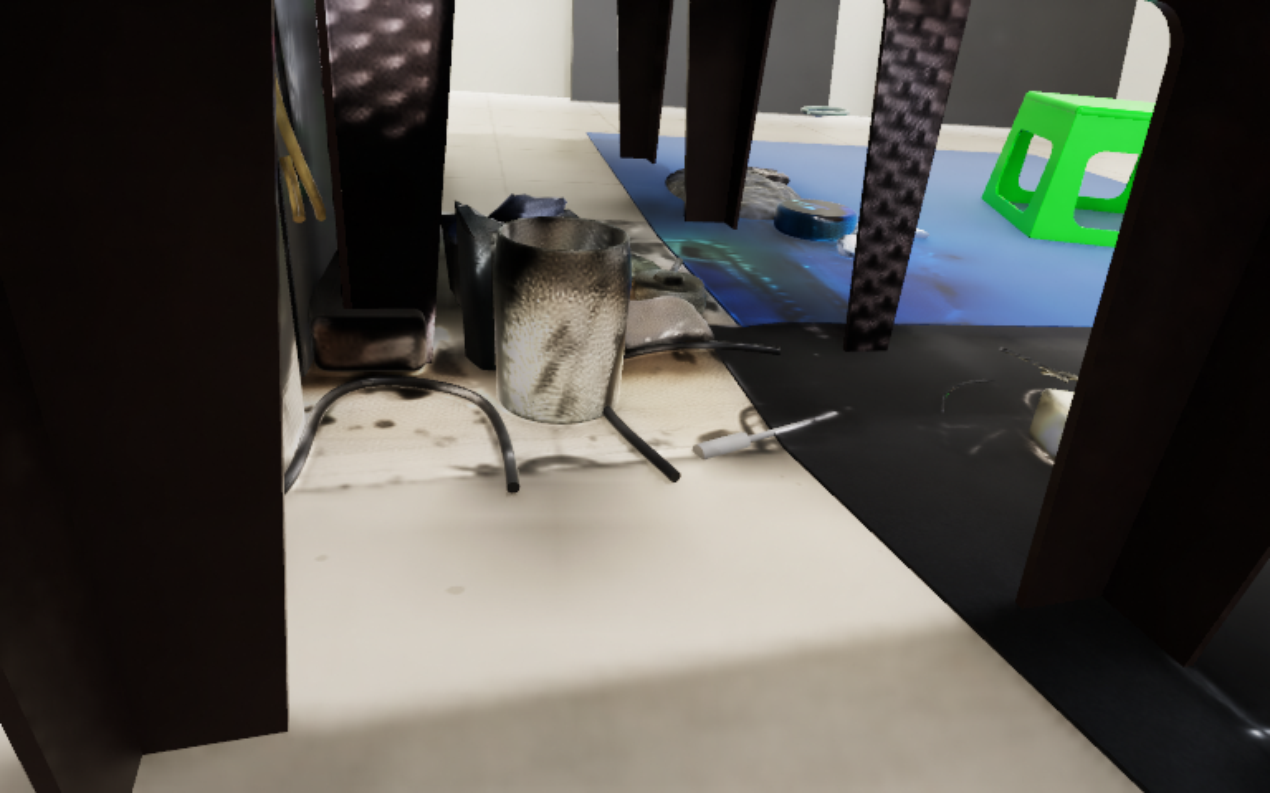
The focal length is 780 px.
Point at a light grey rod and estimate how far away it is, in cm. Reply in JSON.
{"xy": [728, 445], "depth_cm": 55.2}
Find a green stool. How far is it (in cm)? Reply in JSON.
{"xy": [1047, 217], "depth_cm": 118.7}
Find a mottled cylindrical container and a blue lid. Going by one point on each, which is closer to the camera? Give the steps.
Mottled cylindrical container: pixel (574, 298), depth ≈ 52.3 cm
Blue lid: pixel (834, 225), depth ≈ 107.1 cm
Compare the depths: 52.3 < 107.1
Closer: mottled cylindrical container
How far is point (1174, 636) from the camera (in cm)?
39.5
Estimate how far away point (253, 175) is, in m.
0.226
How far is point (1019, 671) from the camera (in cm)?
38.3
